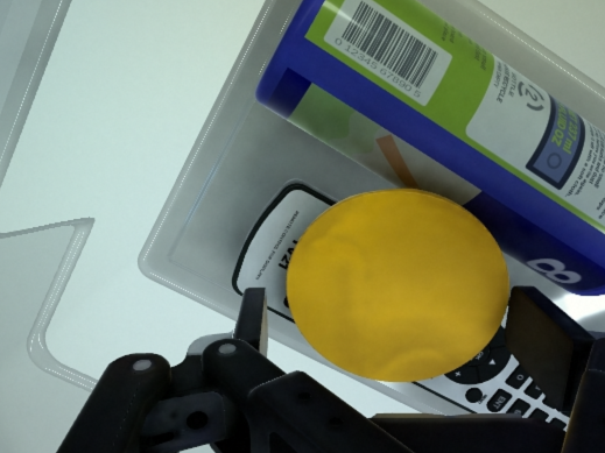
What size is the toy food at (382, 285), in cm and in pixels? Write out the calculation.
Real size ≈ 7.2 cm
Edges: (287, 285), (509, 285)
Size in pixels = 509 - 287 = 222 px
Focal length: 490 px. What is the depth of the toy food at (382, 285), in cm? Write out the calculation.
Distance = focal length × real size / size in pixels = 490 × 7.2 / 222 = 15.9 cm
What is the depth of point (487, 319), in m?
0.161
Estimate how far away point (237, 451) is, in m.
0.115
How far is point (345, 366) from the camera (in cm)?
17.9
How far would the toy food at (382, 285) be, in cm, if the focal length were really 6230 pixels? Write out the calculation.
Distance = focal length × real size / size in pixels = 6230 × 7.2 / 222 = 202.1 cm
